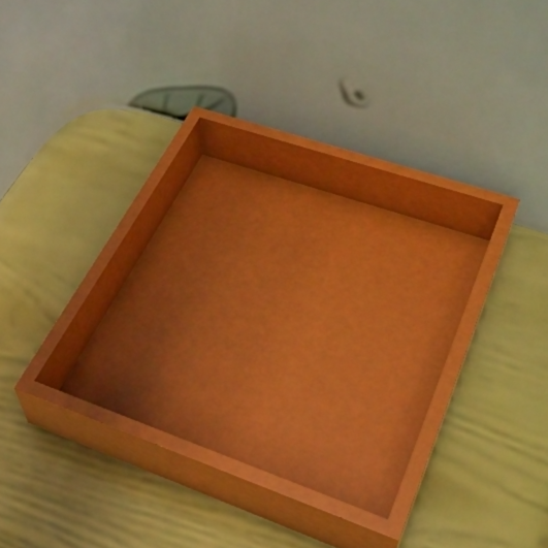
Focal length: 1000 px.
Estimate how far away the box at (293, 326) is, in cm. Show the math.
Actual span ≈ 21.3 cm
Edges: (97, 257), (456, 384)
Span in pixels = √((456 - 97)² + (384 - 257)²) = 381 px
Depth = focal length × actual span / span in pixels = 1000 × 21.3 / 381 = 55.9 cm
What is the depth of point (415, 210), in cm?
62.5
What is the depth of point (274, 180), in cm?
65.6
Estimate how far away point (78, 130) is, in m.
0.699
